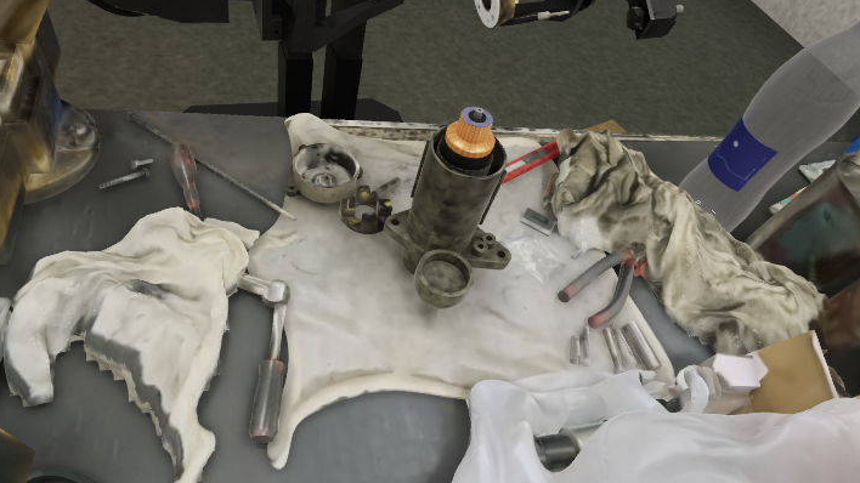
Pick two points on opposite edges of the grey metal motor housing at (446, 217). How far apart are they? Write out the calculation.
True size ≈ 14.8 cm
Opposite edges: (442, 127), (450, 306)
Size in pixels = sqrt((450 - 442)^2 + (306 - 127)^2) = 179 px
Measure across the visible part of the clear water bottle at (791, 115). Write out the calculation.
True size ≈ 7.7 cm
Opposite edges: (762, 86), (820, 144)
Size in pixels = sqrt((820 - 762)^2 + (144 - 86)^2) = 82 px
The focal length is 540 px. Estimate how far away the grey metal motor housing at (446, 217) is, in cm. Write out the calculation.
Distance = focal length * true size / size in pixels = 540 * 14.8 / 179 = 44.6 cm
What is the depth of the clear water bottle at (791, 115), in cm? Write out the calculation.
Distance = focal length * true size / size in pixels = 540 * 7.7 / 82 = 50.7 cm
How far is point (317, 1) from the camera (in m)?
0.353
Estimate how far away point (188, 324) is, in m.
0.417
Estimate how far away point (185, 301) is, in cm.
43.8
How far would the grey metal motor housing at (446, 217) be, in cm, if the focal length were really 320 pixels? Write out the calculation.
Distance = focal length * true size / size in pixels = 320 * 14.8 / 179 = 26.5 cm
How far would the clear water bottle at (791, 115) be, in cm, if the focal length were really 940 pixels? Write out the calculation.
Distance = focal length * true size / size in pixels = 940 * 7.7 / 82 = 88.3 cm
